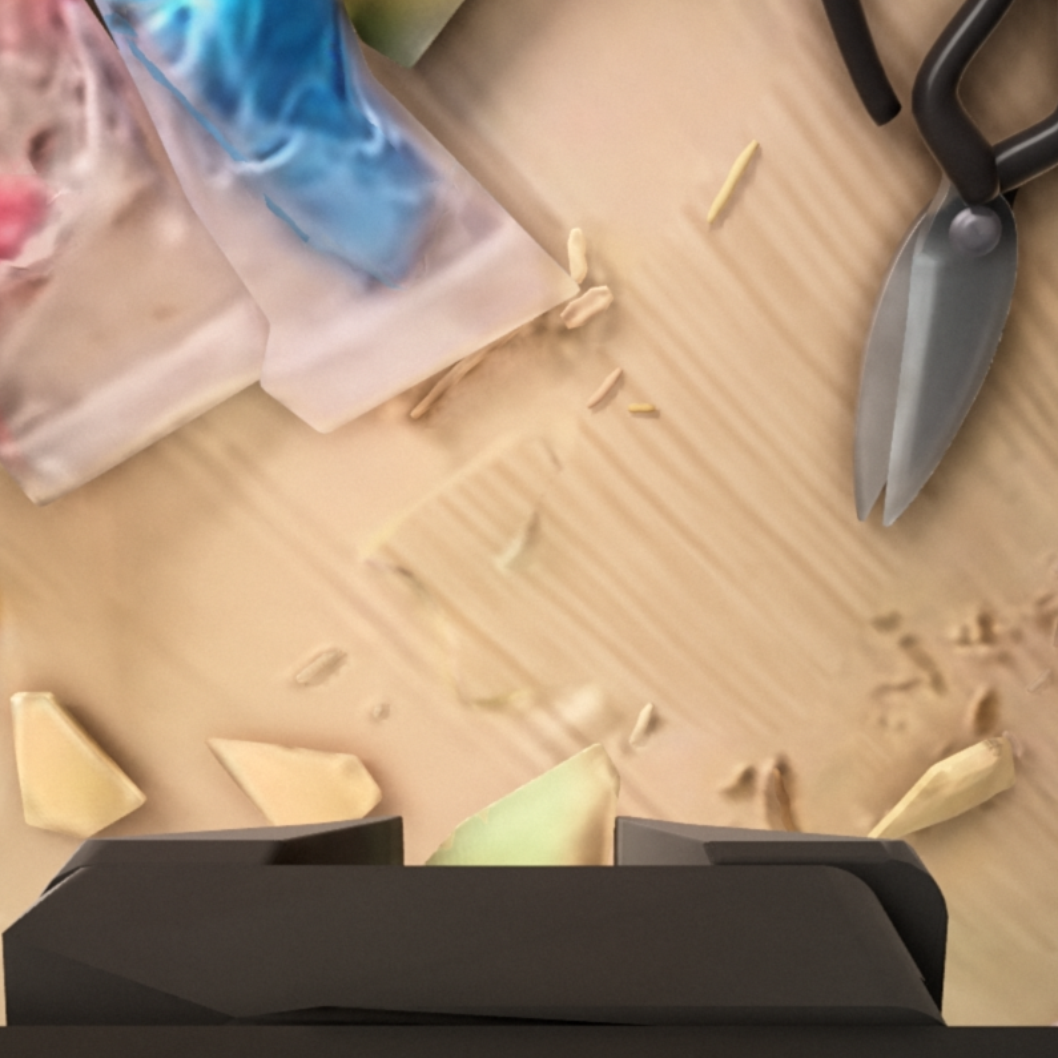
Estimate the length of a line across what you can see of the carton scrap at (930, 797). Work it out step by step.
Physical size ≈ 3.1 cm
Opposite edges: (879, 823), (1012, 756)
Size in pixels = √((1012 − 879)² + (823 − 756)²) = 149 px
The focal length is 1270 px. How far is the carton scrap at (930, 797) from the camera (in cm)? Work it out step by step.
Distance from the camera = focal length × physical size / size in pixels = 1270 × 3.1 / 149 = 26.4 cm
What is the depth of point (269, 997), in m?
0.094
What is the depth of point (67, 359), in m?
0.218
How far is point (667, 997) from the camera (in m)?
0.088
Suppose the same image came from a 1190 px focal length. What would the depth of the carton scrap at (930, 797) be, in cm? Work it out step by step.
Distance from the camera = focal length × physical size / size in pixels = 1190 × 3.1 / 149 = 24.8 cm
